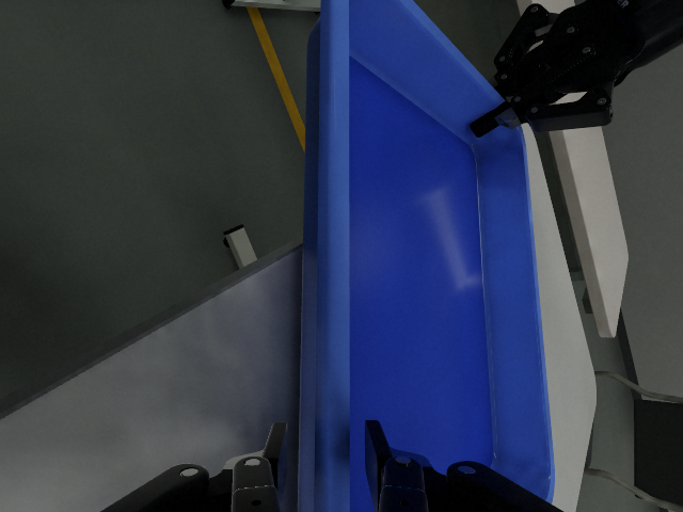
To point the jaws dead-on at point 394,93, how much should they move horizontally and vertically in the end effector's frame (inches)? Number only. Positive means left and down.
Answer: [-2.2, -8.6]
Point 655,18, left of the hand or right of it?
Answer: right
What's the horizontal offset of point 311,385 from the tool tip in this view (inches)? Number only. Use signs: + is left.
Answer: 0.3
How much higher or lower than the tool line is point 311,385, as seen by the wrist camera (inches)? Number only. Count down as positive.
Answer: -0.7
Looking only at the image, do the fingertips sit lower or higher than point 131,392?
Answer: lower
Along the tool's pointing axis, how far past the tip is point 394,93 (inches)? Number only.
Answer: 5.1
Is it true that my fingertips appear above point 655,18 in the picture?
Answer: no
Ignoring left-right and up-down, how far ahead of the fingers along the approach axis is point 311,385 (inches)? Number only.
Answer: 1.0
